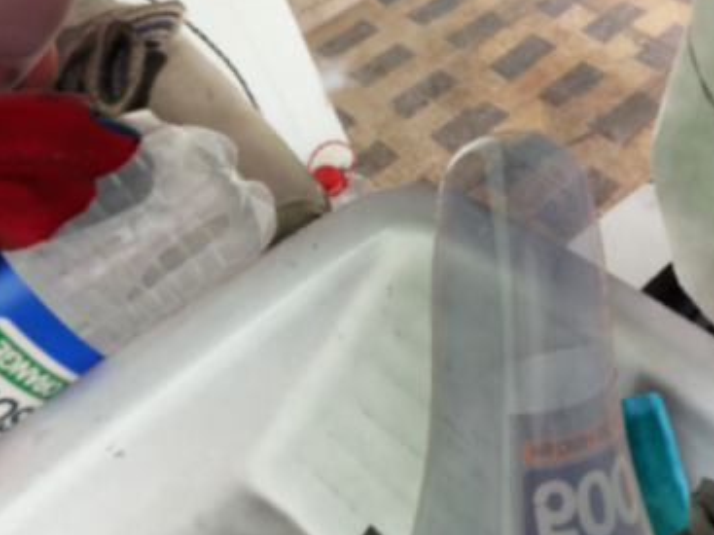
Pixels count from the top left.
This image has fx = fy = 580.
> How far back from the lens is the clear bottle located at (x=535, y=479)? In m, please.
0.122 m.
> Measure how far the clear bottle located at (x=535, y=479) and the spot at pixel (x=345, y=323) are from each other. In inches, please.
9.2 in.
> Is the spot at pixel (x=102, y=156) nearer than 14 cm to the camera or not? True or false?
False.
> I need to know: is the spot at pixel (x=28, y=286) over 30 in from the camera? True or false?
False.
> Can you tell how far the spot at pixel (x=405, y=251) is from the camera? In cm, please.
33.3 cm.
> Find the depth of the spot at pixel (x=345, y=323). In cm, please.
35.2 cm.
